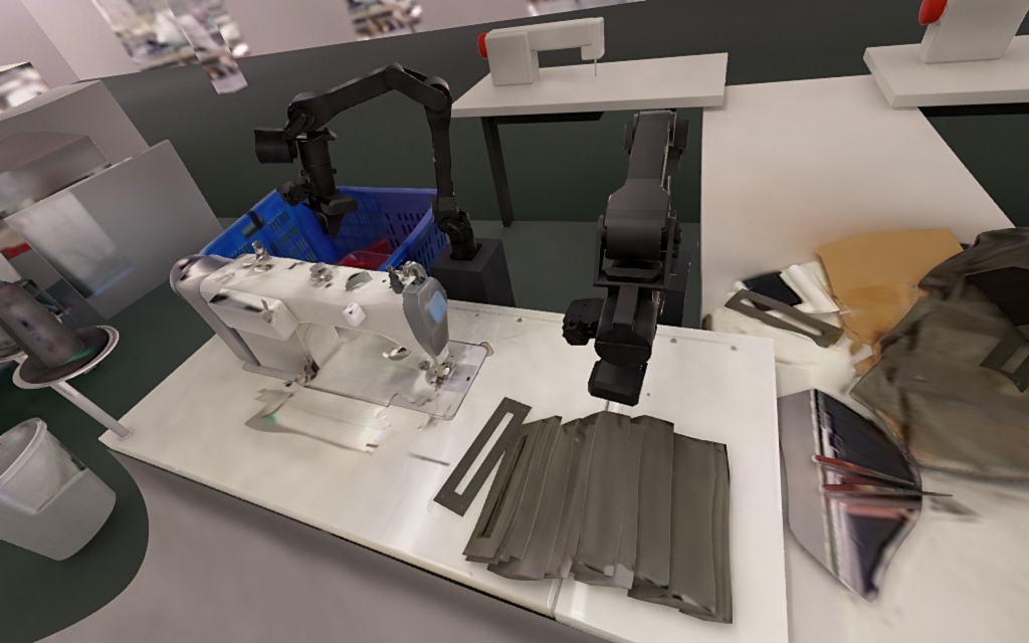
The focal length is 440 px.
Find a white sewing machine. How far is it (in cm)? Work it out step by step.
Position in the image: (329, 328)
Opposite edges: (175, 284), (488, 352)
Apparent size = sqrt((488 - 175)**2 + (352 - 284)**2) = 320 px
True size ~ 58.7 cm
Depth = focal length * true size / apparent size = 440 * 58.7 / 320 = 80.7 cm
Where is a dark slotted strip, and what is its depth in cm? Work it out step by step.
Position in the image: (457, 499)
Opposite edges: (447, 509), (516, 400)
Apparent size = sqrt((516 - 447)**2 + (509 - 400)**2) = 129 px
True size ~ 20.3 cm
Depth = focal length * true size / apparent size = 440 * 20.3 / 129 = 69.2 cm
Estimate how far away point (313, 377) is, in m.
0.879
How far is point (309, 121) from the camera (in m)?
0.828
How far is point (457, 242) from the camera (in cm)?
106.8
